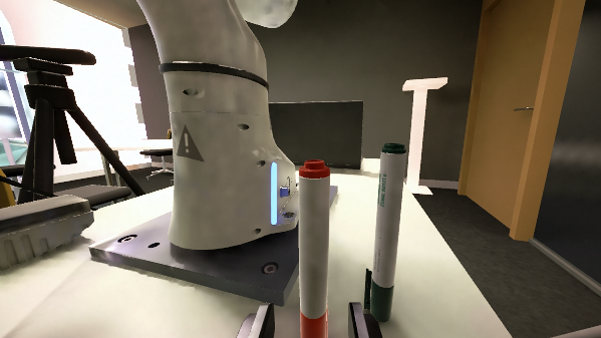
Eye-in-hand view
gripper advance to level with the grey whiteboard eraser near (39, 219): 112 mm.
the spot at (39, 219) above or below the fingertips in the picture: Above.
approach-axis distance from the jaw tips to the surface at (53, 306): 47 mm.
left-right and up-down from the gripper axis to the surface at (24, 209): Left by 346 mm, up by 4 mm.
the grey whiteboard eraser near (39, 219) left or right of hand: Left.
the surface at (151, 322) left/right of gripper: Left.
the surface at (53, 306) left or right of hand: Left.
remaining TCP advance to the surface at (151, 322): 34 mm.
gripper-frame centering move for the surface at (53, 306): Left by 226 mm, down by 52 mm.
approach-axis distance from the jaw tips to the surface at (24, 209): 120 mm.
